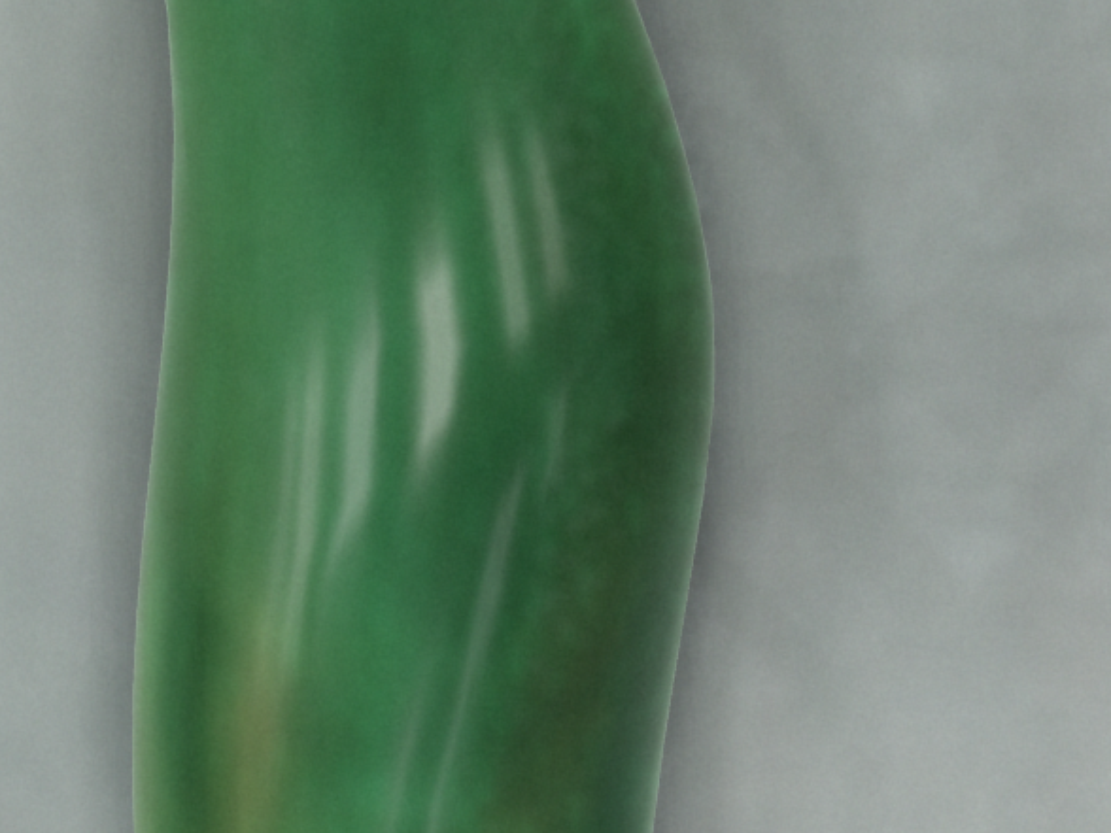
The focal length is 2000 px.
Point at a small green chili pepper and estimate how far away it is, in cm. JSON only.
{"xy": [429, 550], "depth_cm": 9.4}
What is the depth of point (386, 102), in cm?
8.8
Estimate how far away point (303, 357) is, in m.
0.092
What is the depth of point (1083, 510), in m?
0.123
